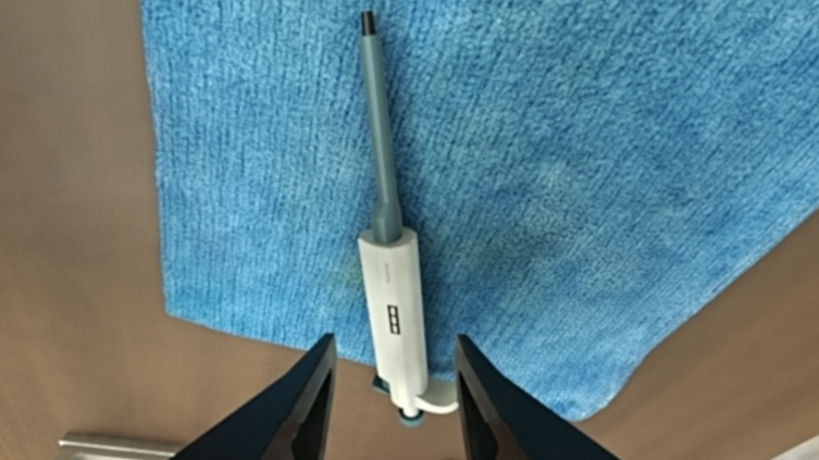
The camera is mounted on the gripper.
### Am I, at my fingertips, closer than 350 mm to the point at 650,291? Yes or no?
Yes.

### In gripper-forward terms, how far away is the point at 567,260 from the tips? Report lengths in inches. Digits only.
2.3

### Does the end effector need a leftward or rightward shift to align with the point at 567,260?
right

